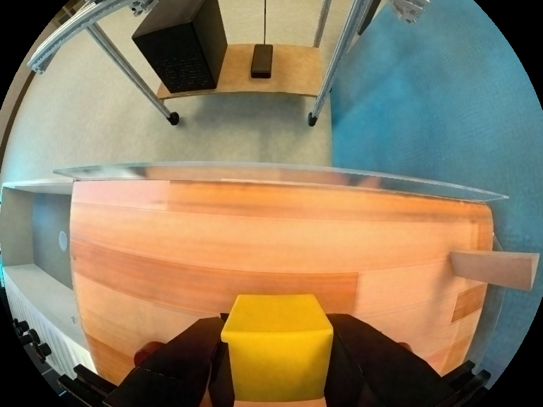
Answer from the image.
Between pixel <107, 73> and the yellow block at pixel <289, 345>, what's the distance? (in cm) 146.6 centimetres
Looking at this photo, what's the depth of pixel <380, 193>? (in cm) 10.9 centimetres
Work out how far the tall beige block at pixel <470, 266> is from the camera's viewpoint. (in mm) 84 millimetres
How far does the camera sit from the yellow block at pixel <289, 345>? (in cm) 4.0 centimetres
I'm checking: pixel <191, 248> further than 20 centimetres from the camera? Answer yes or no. no
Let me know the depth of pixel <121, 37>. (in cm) 76.0 centimetres
